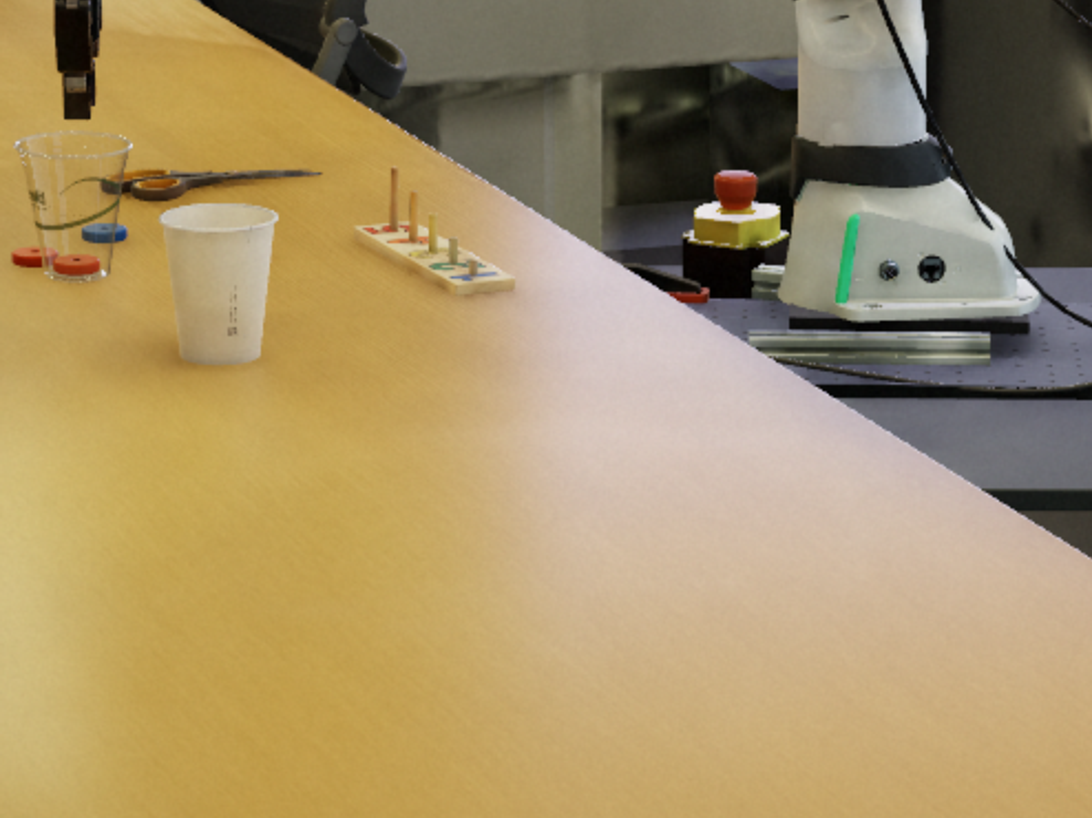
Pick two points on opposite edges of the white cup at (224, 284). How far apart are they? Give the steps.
Physical size ≈ 7.3 cm
Opposite edges: (170, 284), (267, 284)
Apparent size = 267 − 170 = 97 px
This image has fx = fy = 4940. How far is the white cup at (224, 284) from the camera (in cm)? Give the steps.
Distance = focal length × physical size / apparent size = 4940 × 7.3 / 97 = 371.8 cm
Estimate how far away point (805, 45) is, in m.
4.108
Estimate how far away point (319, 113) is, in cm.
461.9
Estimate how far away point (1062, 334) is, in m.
4.200
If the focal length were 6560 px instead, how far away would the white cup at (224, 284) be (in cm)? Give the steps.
Distance = focal length × physical size / apparent size = 6560 × 7.3 / 97 = 493.7 cm
